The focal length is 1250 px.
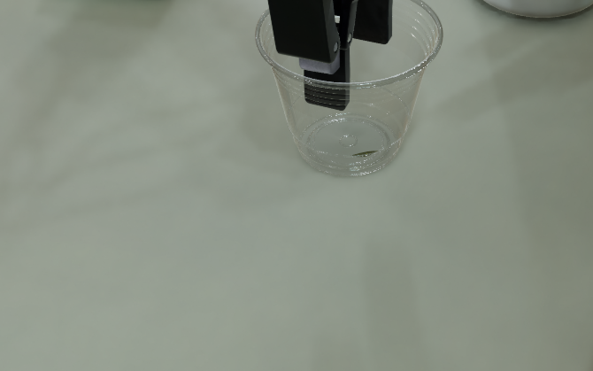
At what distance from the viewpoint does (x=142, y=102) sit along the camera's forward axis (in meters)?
0.712

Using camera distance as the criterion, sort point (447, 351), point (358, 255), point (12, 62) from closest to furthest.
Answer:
point (447, 351) < point (358, 255) < point (12, 62)

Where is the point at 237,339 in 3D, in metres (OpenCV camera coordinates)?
(-0.027, 0.070, 0.573)

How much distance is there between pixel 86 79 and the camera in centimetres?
73.1

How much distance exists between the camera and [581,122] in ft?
2.258

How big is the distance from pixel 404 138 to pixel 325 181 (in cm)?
5.6

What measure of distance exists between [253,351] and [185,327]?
0.036 meters

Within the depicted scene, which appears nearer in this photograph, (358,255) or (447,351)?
(447,351)

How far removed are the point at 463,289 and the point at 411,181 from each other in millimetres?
82

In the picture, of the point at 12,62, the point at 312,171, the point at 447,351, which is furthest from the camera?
the point at 12,62

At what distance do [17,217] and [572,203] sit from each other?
28.4 cm

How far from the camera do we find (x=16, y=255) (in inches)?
24.36

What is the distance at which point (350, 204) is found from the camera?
2.105 feet

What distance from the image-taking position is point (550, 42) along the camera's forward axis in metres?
0.747

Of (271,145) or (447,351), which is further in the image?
(271,145)

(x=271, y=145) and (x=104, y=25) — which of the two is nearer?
(x=271, y=145)

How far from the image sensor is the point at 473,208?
63.7cm

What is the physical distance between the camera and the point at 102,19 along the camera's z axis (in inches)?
30.65

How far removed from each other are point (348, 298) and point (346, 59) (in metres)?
0.114

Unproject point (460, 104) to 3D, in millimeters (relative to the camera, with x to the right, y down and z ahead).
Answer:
(92, -45, 703)

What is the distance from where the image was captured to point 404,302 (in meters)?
0.588

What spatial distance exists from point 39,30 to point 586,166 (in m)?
0.342

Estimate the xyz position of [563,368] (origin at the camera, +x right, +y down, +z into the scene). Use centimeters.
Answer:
(11.8, 8.1, 55.5)
